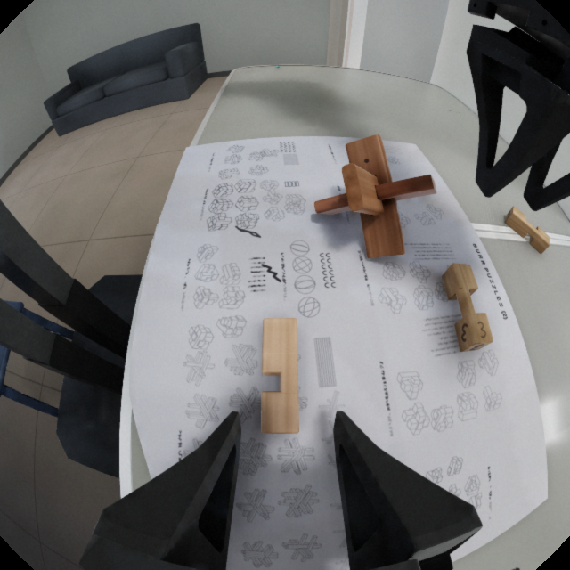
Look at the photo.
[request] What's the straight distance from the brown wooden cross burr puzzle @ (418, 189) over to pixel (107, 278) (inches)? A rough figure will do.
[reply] 35 in
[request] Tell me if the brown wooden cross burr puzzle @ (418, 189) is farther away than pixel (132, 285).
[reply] no
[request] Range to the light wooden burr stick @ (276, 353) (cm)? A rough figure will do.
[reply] 13 cm
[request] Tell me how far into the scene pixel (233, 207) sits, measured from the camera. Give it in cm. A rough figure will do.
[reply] 21 cm
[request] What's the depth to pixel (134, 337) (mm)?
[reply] 154 mm
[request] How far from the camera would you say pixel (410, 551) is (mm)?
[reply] 29 mm
